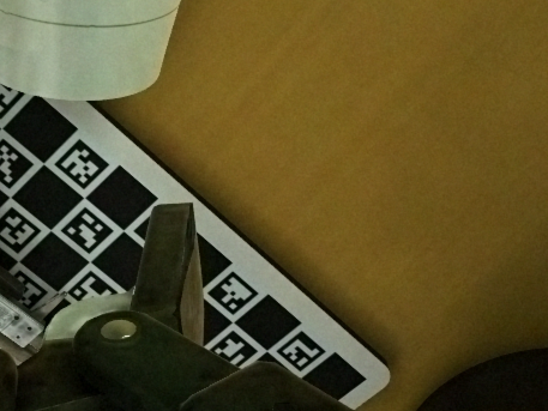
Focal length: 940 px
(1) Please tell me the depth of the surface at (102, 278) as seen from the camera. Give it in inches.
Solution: approximately 14.7 inches
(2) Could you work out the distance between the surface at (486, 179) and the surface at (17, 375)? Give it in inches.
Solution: approximately 10.9 inches
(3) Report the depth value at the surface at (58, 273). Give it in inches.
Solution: approximately 14.6 inches
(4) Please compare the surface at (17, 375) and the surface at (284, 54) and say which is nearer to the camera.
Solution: the surface at (17, 375)
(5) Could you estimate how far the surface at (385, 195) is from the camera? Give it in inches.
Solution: approximately 14.4 inches
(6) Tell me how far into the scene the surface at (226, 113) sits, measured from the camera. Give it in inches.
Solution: approximately 13.7 inches
